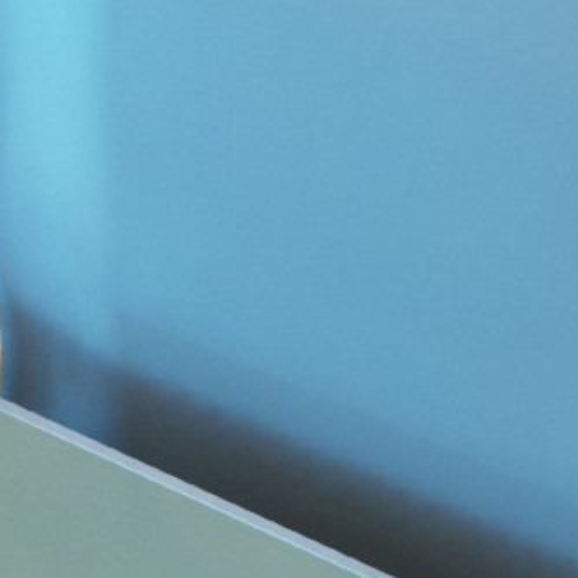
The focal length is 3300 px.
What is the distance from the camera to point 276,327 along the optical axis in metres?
0.91

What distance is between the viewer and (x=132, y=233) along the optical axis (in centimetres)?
93.7

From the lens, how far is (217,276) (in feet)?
3.02

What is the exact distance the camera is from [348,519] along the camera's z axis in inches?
36.58

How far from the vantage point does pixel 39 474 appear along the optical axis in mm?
946

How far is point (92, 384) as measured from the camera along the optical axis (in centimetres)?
98.4

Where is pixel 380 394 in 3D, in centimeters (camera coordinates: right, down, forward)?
(2.5, 2.9, 89.5)

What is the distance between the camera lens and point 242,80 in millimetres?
886

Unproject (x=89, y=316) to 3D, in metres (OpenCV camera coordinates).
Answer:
(-0.058, 0.008, 0.968)

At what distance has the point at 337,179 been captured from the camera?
34.47 inches

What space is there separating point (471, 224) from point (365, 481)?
10.0cm

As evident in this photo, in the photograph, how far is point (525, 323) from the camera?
85.0 cm

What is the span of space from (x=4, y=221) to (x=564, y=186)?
0.731ft

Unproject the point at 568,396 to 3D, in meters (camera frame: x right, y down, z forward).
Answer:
(0.072, 0.028, 0.849)
